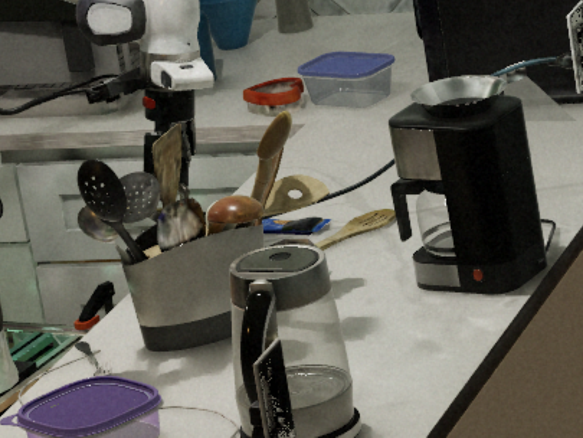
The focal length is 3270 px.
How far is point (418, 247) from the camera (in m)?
4.836
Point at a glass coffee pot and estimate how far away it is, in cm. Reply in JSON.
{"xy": [432, 198], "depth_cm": 462.0}
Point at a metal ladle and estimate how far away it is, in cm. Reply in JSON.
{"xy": [92, 225], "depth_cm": 447.4}
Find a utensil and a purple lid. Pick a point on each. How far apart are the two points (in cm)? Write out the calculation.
Utensil: pixel (187, 224), depth ~ 451.5 cm
Purple lid: pixel (117, 395), depth ~ 429.2 cm
Difference across the image ~ 22.4 cm
Depth difference = 451.5 - 429.2 = 22.3 cm
Straight-line distance = sqrt(difference across the image**2 + depth difference**2) = sqrt(22.4**2 + 22.3**2) = 31.6 cm
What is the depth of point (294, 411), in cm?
411.9
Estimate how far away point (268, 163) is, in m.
4.538
